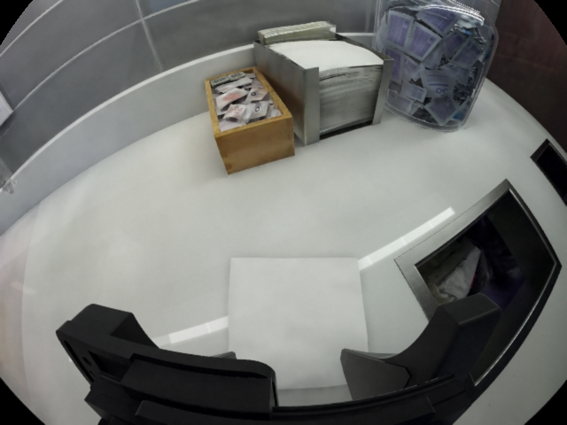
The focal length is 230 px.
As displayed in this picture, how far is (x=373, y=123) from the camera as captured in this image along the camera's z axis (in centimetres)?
31.1

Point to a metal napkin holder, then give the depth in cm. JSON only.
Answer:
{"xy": [304, 88], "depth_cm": 22.0}

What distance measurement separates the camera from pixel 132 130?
325 mm

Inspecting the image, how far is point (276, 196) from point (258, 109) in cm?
10.4

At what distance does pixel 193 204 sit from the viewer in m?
0.26

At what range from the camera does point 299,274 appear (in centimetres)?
20.2

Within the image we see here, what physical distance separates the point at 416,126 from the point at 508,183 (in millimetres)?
191

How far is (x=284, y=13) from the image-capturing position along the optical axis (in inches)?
10.89

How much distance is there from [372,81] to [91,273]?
1.464ft

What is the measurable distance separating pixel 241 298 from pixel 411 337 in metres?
0.16

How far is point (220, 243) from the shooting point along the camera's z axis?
0.23m

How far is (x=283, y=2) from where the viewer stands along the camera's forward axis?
0.844ft

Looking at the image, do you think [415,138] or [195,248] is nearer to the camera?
[195,248]

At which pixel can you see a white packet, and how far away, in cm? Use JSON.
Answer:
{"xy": [221, 100], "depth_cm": 26.4}

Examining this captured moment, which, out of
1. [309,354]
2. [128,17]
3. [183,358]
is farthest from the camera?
[128,17]

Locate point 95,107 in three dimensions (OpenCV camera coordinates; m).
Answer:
(-0.325, -0.181, 0.266)

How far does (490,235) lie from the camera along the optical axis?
0.35 meters

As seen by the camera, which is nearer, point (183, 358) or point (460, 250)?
point (183, 358)

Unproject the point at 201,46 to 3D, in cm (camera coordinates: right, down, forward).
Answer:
(-13.1, -26.7, 27.9)
